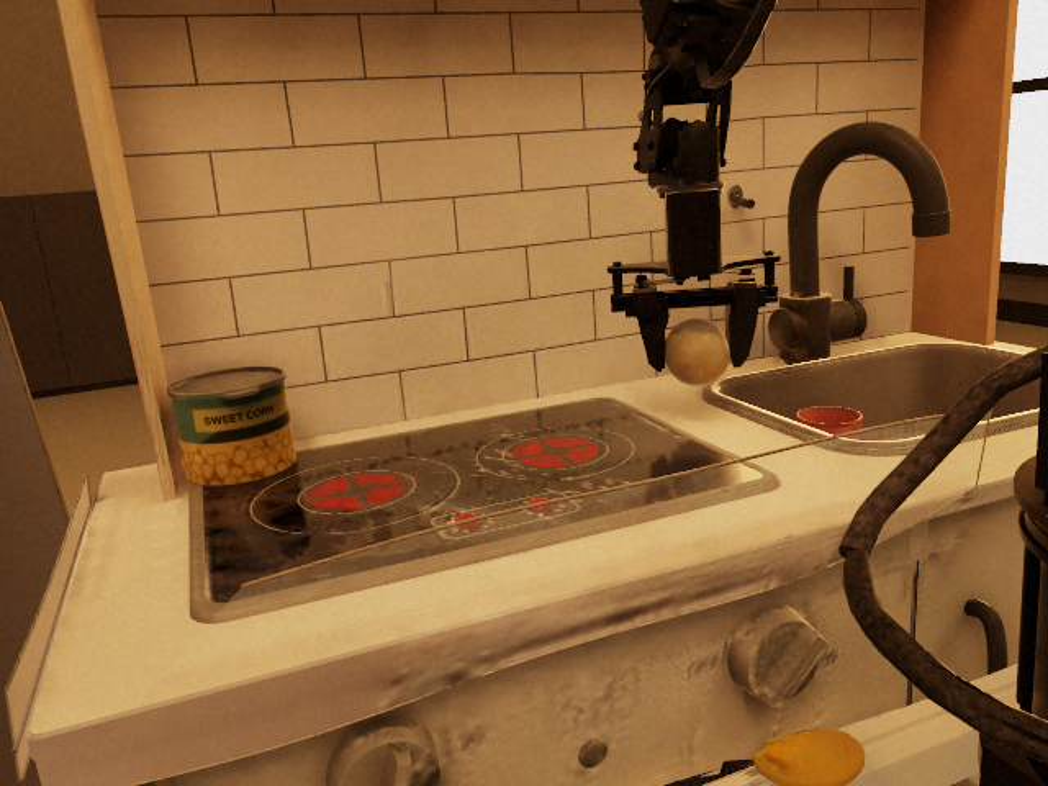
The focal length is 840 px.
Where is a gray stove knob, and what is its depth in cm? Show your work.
Position in the image: (778, 632)
Endpoints: (741, 687), (807, 621)
Size in the image = sqrt((807 - 741)**2 + (687 - 621)**2) = 93 px
Actual size ~ 4.1 cm
Depth = focal length * actual size / size in the image = 840 * 4.1 / 93 = 37.0 cm
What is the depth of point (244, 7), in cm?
48.7
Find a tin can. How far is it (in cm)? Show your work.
Position in the image: (213, 421)
Endpoints: (176, 433), (289, 419)
Size in the image = sqrt((289 - 176)**2 + (433 - 419)**2) = 114 px
Actual size ~ 6.1 cm
Depth = focal length * actual size / size in the image = 840 * 6.1 / 114 = 44.9 cm
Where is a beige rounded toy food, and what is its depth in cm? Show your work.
Position in the image: (686, 357)
Endpoints: (697, 317), (697, 386)
Size in the image = 386 - 317 = 69 px
Actual size ~ 4.4 cm
Depth = focal length * actual size / size in the image = 840 * 4.4 / 69 = 53.6 cm
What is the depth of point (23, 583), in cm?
82.8
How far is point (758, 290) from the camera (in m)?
0.497
